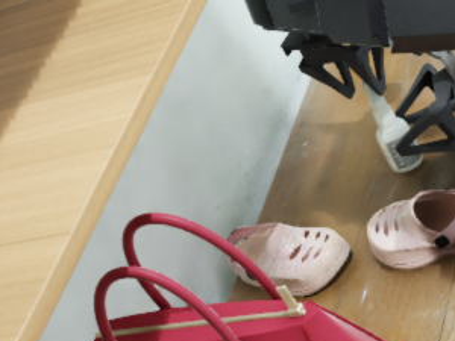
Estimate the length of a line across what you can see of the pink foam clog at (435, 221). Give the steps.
Physical size ≈ 7.2 cm
Edges: (428, 191), (444, 255)
Size in the image = √((444 - 428)² + (255 - 191)²) = 66 px
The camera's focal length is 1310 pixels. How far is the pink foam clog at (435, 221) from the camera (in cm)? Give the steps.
Distance = focal length · physical size / size in the image = 1310 · 7.2 / 66 = 142.9 cm
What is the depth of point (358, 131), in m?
1.635
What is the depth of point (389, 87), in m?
1.671
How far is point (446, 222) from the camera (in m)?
1.411
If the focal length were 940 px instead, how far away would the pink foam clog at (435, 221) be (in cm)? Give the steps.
Distance = focal length · physical size / size in the image = 940 · 7.2 / 66 = 102.5 cm
